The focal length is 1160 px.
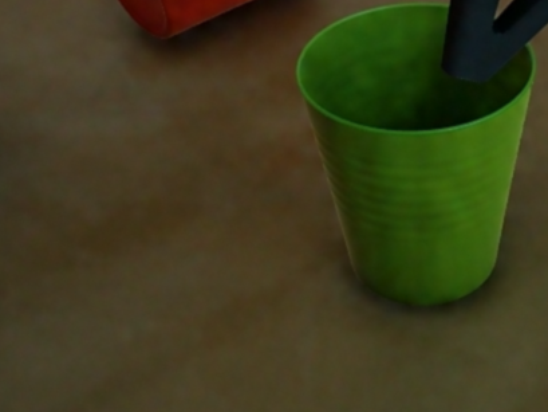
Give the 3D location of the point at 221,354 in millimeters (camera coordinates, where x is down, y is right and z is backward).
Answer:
(49, -17, -393)

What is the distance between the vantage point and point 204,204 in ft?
1.495

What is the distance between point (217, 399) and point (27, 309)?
8.5 cm

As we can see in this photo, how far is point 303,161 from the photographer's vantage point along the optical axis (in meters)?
0.470

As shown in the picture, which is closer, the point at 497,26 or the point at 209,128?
the point at 497,26

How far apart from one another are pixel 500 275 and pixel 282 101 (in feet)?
0.470

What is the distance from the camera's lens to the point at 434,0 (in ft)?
1.833

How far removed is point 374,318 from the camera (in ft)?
1.303

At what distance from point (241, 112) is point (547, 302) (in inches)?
6.68

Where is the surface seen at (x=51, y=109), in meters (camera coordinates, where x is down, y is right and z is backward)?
(-0.042, -0.096, -0.519)

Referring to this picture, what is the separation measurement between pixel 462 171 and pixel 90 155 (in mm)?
192

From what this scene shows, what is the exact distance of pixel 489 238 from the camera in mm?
385

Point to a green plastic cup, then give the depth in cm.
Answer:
(393, 93), 41.1 cm

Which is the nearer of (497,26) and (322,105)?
(497,26)

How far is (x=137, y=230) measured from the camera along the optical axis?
448mm

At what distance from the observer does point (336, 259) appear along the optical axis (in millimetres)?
422

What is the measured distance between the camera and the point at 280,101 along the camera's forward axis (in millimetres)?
505
